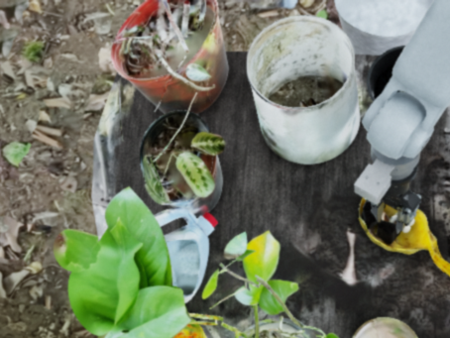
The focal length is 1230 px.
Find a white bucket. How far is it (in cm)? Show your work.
Position in the image: (323, 73)
Edge pixels: (295, 15), (309, 164)
Span in pixels = sqrt((309 - 295)**2 + (164 - 15)**2) = 150 px
Real span ~ 26.5 cm
Distance from the camera = focal length * real span / span in pixels = 1230 * 26.5 / 150 = 217.3 cm
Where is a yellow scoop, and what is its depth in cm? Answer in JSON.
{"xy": [422, 242], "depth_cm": 205.9}
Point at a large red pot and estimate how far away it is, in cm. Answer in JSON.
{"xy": [172, 67], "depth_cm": 214.4}
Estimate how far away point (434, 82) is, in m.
1.721
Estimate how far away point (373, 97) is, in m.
2.101
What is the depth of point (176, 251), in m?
2.138
